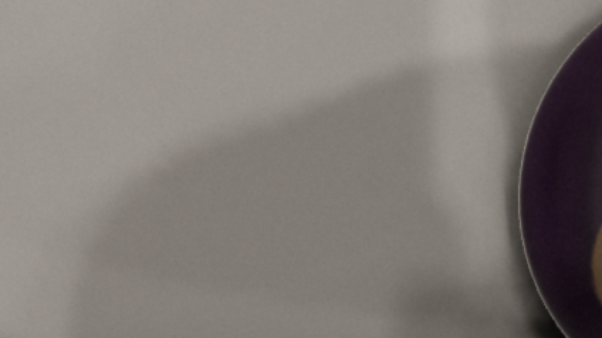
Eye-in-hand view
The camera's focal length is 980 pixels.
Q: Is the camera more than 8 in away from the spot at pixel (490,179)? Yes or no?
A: no
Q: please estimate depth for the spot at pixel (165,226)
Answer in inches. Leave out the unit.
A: 4
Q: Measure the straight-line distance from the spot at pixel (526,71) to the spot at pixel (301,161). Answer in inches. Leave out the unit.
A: 1
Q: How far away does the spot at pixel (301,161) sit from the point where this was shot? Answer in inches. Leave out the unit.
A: 4
